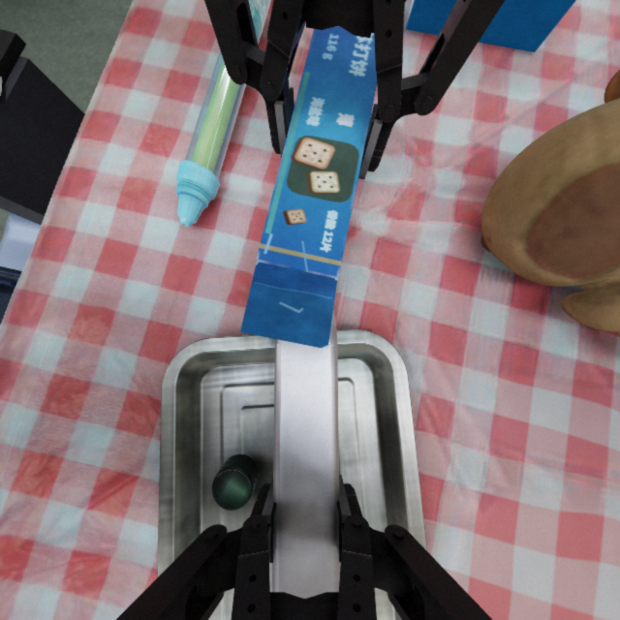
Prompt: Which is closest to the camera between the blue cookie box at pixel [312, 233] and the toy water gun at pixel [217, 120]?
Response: the blue cookie box

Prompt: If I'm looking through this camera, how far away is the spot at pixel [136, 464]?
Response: 17.7 cm

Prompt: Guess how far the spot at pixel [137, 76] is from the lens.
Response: 22.0 cm

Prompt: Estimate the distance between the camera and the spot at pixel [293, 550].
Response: 12.0 cm

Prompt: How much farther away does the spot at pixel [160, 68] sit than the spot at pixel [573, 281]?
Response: 7.9 cm

